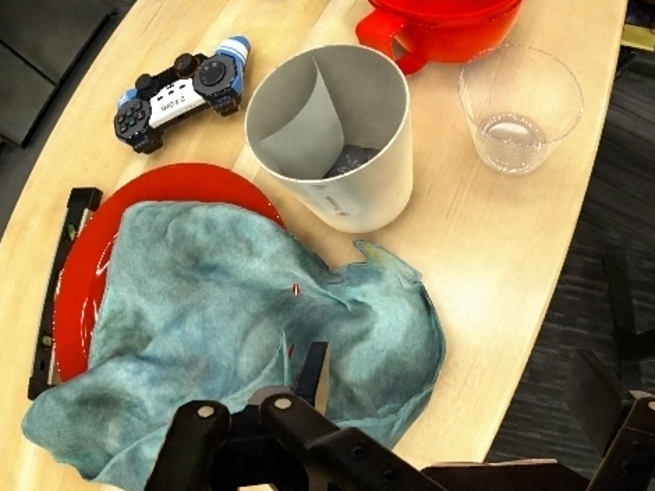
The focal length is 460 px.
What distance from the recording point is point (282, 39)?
436 millimetres

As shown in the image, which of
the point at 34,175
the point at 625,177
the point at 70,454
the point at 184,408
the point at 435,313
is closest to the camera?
the point at 184,408

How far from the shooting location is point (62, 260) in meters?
0.415

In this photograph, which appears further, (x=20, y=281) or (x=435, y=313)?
(x=20, y=281)

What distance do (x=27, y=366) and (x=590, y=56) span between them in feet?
2.118

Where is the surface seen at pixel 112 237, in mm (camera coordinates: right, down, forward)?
(-205, -12, 402)

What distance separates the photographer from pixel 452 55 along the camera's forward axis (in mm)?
351

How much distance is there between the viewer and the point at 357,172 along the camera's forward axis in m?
0.237

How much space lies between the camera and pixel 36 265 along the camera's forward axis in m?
0.446

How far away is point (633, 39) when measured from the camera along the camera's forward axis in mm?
1095

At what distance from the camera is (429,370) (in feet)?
0.963

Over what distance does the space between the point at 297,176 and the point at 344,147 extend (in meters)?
0.047

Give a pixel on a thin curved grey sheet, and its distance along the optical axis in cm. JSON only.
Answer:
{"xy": [296, 145], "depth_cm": 27.7}

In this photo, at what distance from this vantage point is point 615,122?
4.275ft

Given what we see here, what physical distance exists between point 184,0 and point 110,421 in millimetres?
489

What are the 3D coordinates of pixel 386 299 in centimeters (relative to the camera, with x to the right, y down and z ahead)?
(4.3, 3.9, 32.9)

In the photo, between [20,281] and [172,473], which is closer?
[172,473]

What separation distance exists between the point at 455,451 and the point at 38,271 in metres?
0.460
